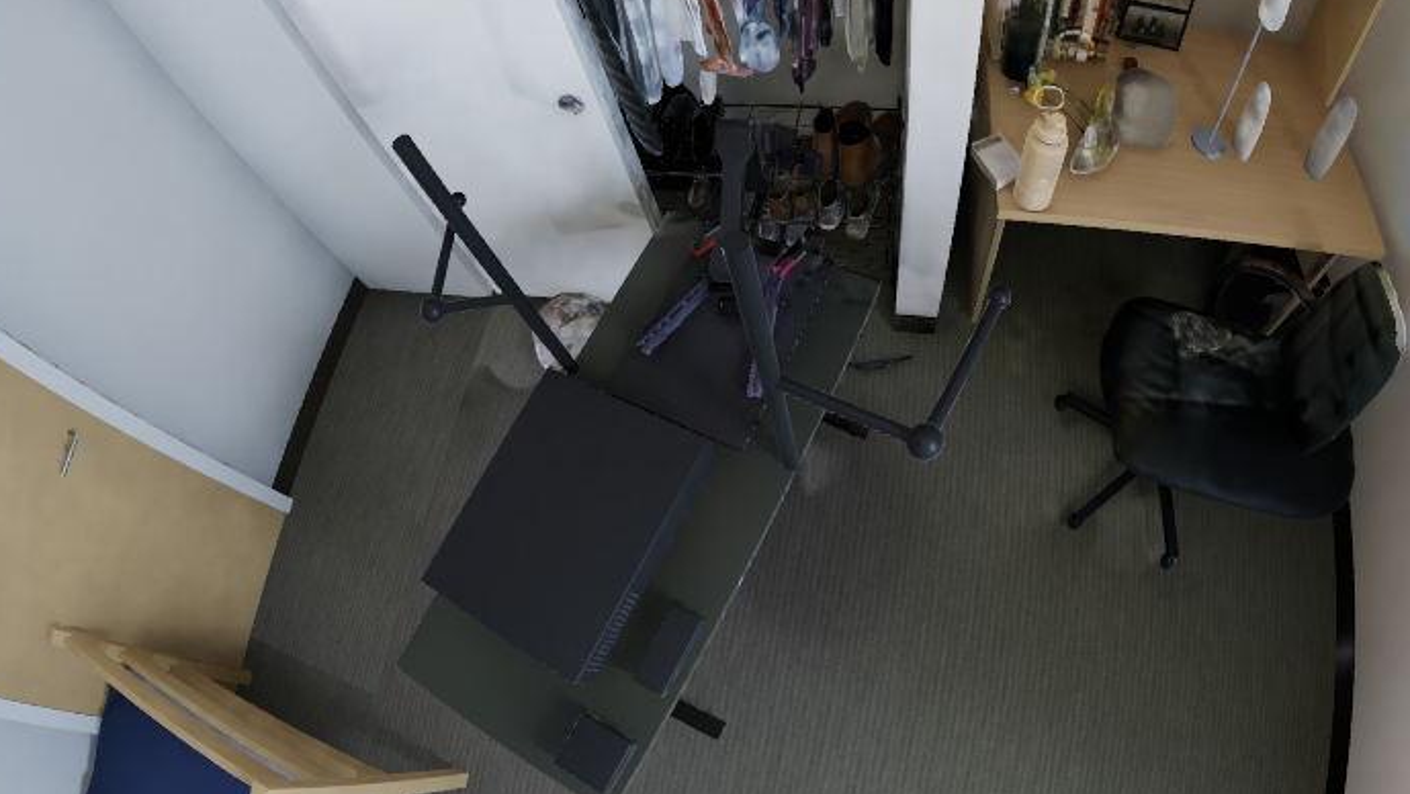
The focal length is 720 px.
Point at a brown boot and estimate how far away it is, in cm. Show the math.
Location: (874, 156)
Opposite edges: (866, 124), (866, 188)
Size in pixels = 188 - 124 = 64 px
Physical size ~ 17.0 cm
Depth = focal length * physical size / size in pixels = 720 * 17.0 / 64 = 191.2 cm
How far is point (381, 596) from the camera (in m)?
2.12
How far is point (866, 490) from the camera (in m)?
2.01
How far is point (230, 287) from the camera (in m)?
2.08
